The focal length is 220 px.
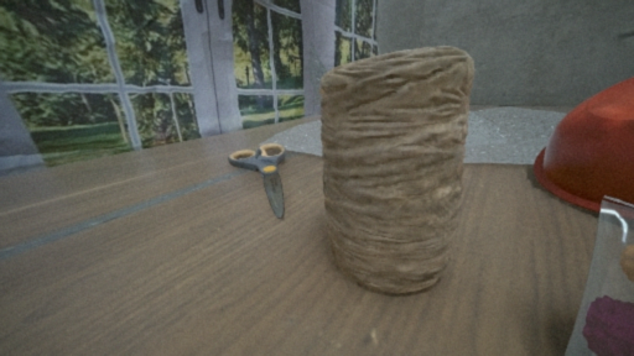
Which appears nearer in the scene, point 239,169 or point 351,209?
point 351,209

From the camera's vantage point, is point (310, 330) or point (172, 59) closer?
point (310, 330)

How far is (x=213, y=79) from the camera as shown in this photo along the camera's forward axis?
0.47 m

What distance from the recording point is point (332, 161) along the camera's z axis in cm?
9.7

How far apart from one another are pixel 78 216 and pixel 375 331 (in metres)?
0.26

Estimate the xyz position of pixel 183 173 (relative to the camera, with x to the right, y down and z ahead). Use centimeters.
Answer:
(-17.5, -0.6, 28.3)

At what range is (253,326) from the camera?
9.8cm

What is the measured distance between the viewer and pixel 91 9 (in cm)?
31.6

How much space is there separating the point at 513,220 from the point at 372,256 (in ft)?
0.45

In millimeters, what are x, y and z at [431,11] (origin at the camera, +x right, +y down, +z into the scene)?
(446, -649, 838)

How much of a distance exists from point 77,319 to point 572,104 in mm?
1130

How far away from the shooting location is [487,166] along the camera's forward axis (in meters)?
0.26

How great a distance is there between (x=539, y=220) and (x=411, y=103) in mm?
171

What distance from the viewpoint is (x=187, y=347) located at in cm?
9.1

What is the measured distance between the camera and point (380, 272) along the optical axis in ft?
0.34

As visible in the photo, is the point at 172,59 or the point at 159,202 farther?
the point at 172,59

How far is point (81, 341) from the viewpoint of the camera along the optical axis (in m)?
0.10
